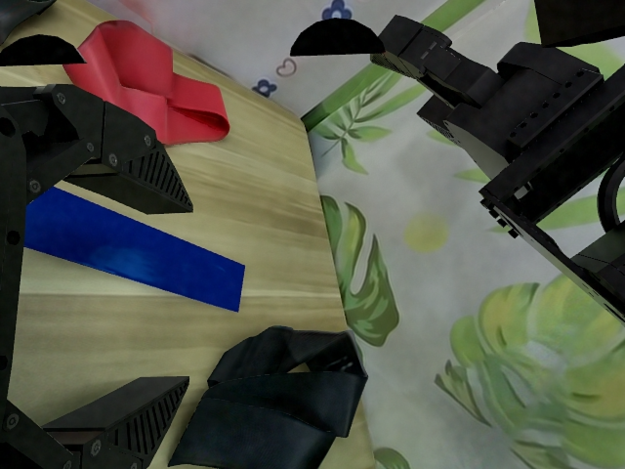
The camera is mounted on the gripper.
<question>Is the blue resistance band @ 55,210 at a shallower depth than the black resistance band @ 313,412?</question>
<answer>Yes.</answer>
<question>What's the camera-distance offset of the spot at pixel 396,451 beyond the spot at pixel 176,360?</question>
<answer>My estimate is 8.7 cm.</answer>
<question>How far off is the spot at pixel 219,347 from whoever took this picture?</question>
<answer>About 28.8 cm.</answer>
<question>distance the blue resistance band @ 55,210 and the black resistance band @ 313,412</question>
<answer>I get 25.9 cm.</answer>
